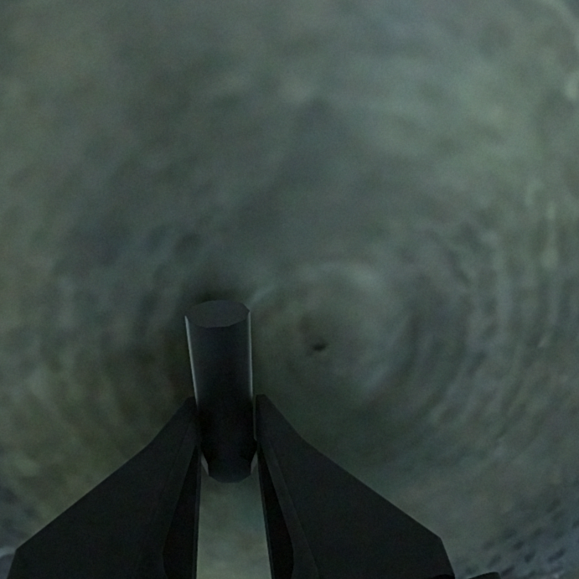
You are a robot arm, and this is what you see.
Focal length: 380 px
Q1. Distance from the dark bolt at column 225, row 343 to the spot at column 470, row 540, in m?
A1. 0.158 meters

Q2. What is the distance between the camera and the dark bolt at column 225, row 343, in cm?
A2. 8.6 centimeters

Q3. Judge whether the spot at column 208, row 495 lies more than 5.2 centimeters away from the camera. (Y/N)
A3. Y

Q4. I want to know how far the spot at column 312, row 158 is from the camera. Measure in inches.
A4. 3.5 inches

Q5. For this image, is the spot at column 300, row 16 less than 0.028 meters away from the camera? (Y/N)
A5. N

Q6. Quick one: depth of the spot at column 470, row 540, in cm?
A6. 14.1 centimeters

